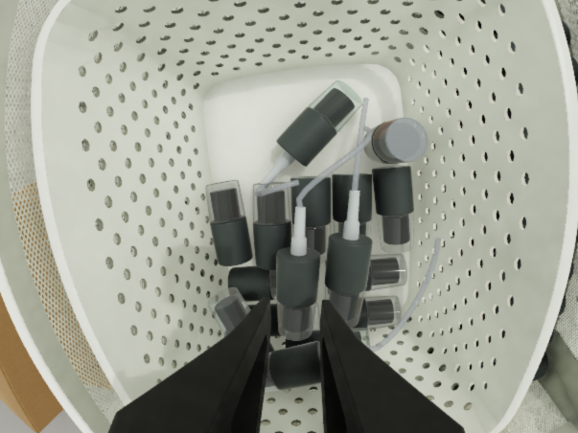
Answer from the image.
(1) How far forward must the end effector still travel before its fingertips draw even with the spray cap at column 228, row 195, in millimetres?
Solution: About 43 mm.
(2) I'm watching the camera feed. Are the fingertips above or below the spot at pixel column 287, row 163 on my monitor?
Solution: Below.
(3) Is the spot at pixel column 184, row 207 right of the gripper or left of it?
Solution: Left.
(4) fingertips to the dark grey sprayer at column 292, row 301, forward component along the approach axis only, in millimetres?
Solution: About 10 mm.
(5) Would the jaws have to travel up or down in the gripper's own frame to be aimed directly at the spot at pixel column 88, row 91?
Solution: Up.
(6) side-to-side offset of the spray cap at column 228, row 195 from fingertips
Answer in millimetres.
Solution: 34 mm left.
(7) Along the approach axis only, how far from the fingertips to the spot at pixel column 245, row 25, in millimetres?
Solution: About 38 mm.
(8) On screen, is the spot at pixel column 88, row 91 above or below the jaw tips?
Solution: Above.
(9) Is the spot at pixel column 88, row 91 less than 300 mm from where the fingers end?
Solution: Yes.
